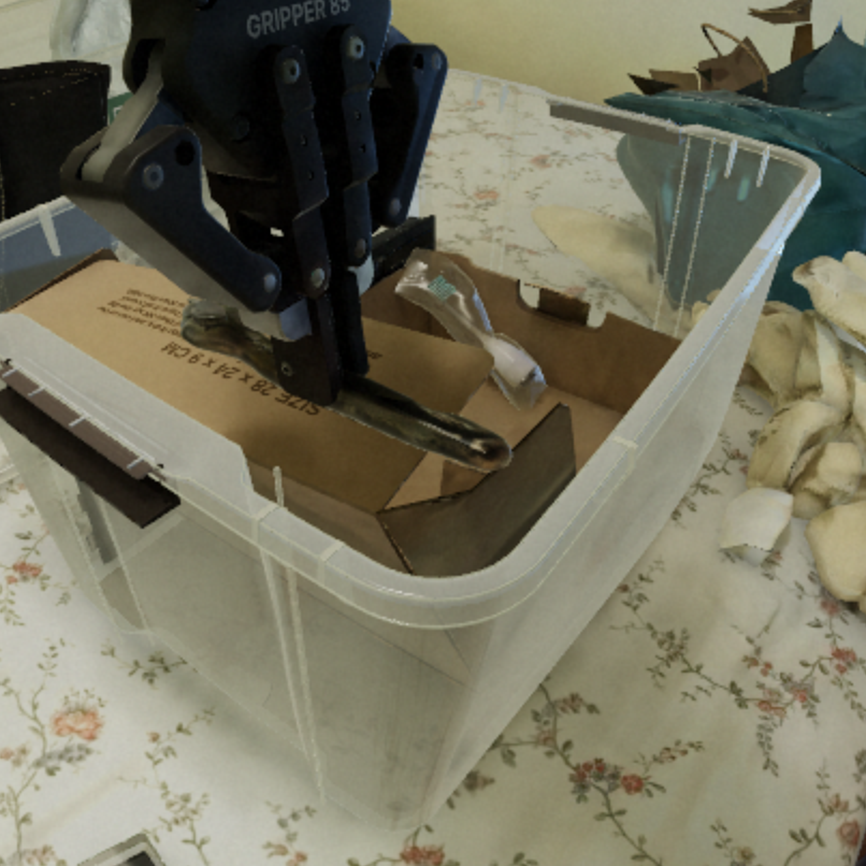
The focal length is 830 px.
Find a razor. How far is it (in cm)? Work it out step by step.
Location: (379, 409)
Opposite edges: (339, 391), (508, 460)
Apparent size = √((508 - 339)² + (460 - 391)²) = 183 px
True size ≈ 5.4 cm
Distance = focal length × true size / apparent size = 830 × 5.4 / 183 = 24.5 cm
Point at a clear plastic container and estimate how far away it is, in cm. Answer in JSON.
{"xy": [613, 231], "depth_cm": 69.0}
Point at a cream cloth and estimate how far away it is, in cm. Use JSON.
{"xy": [817, 428], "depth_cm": 61.4}
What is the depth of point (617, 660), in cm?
51.3
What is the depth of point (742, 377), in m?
0.754
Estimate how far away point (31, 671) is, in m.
0.491
